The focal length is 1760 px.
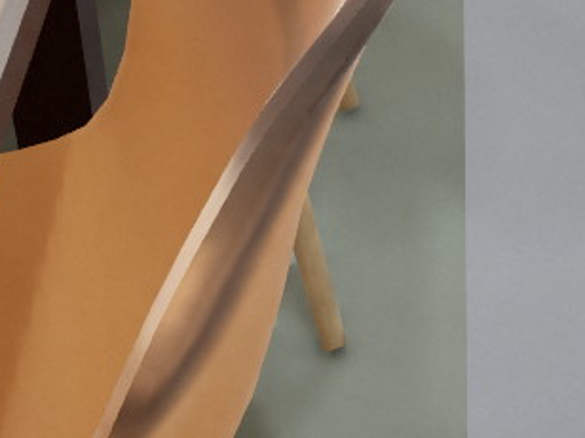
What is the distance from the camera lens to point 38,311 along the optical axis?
105.0cm

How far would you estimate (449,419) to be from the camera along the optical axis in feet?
5.215

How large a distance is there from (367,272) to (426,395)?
7.22 inches

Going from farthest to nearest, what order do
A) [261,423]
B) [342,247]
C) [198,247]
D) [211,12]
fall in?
[342,247] > [261,423] > [211,12] > [198,247]

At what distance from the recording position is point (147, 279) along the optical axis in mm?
1023

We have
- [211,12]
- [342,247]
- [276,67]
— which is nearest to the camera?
[276,67]

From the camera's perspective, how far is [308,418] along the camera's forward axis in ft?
5.247

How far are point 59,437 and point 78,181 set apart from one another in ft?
0.624

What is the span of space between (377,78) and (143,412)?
1405 millimetres

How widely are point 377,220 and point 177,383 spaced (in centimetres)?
116.8

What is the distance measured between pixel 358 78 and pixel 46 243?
0.984m

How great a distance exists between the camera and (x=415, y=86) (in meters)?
2.006

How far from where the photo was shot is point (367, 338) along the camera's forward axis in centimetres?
167.9

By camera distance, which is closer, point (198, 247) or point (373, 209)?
point (198, 247)

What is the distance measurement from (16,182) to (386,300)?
668mm

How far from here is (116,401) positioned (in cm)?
64.3

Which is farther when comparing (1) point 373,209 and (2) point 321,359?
(1) point 373,209

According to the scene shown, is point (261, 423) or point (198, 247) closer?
point (198, 247)

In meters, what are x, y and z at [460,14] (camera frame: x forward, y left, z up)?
(2.121, -0.202, 0.246)

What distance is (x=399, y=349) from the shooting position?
1665 millimetres

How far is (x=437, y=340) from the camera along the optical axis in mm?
1673

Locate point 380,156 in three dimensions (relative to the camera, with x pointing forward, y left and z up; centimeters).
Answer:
(190.5, -9.5, 6.8)

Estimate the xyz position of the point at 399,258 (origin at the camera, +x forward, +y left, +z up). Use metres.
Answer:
(1.769, -0.108, -0.040)
